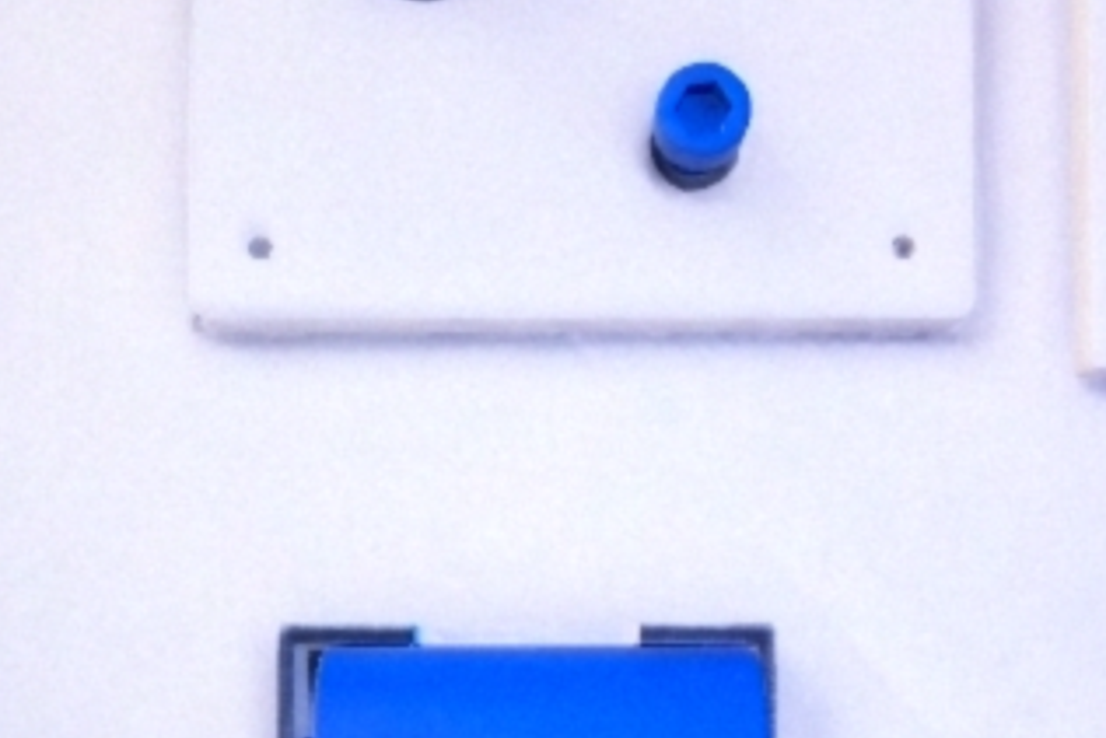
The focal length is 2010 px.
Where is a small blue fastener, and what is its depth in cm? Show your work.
Pixel: (701, 110)
Edges: (701, 63), (701, 174)
Span in the image = 174 − 63 = 111 px
Real span ≈ 1.4 cm
Distance = focal length × real span ÷ span in the image = 2010 × 1.4 ÷ 111 = 25.4 cm
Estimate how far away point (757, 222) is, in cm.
28.0
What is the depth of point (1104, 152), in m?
0.281
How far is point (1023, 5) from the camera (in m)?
0.290
